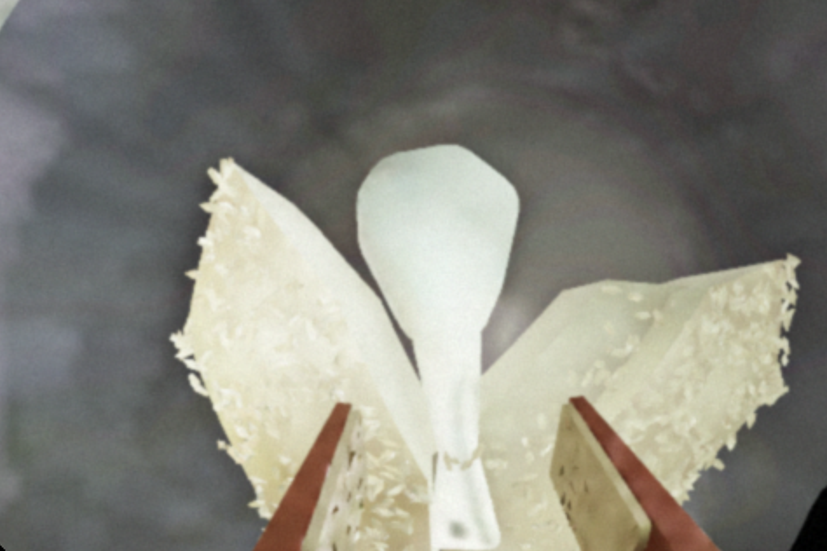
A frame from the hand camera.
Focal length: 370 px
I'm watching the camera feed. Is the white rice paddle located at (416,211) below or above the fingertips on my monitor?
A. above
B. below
A
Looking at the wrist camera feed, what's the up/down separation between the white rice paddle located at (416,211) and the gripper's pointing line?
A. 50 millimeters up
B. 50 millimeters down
A
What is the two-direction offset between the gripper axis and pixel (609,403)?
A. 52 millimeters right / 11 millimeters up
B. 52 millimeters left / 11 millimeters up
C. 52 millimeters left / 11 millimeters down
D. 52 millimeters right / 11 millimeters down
D
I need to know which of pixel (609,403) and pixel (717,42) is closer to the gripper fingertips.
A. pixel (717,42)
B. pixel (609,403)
B
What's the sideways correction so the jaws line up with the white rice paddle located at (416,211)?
12 millimeters left
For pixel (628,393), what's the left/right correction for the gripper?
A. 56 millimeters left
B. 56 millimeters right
B
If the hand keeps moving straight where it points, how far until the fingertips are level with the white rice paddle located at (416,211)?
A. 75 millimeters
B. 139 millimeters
A
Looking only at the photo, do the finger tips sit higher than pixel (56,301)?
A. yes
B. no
B
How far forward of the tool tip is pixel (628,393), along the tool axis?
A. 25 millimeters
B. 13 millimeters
A
